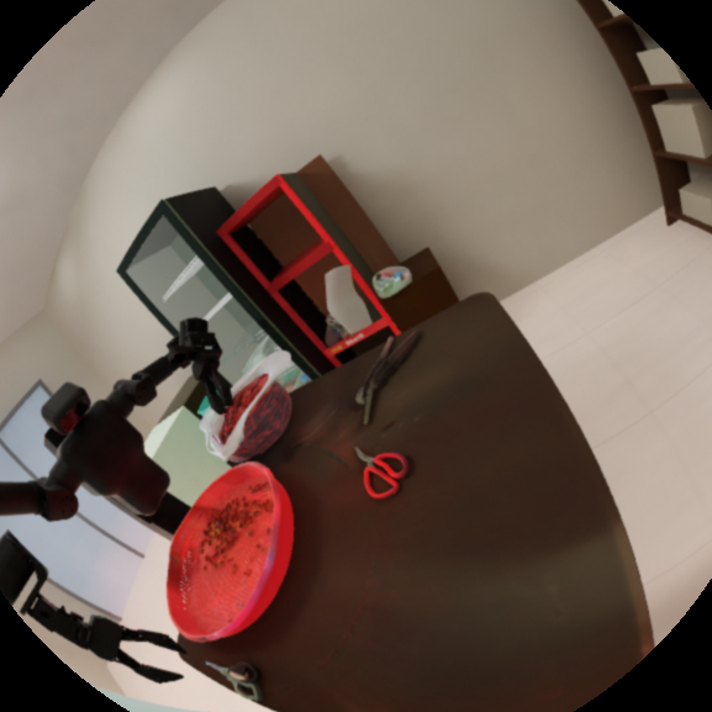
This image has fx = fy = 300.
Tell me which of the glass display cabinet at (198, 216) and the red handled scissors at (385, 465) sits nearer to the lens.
red handled scissors
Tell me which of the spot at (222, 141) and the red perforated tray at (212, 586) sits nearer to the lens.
red perforated tray at (212, 586)
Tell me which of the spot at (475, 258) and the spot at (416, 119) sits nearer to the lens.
spot at (416, 119)
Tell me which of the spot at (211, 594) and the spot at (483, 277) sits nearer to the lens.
spot at (211, 594)
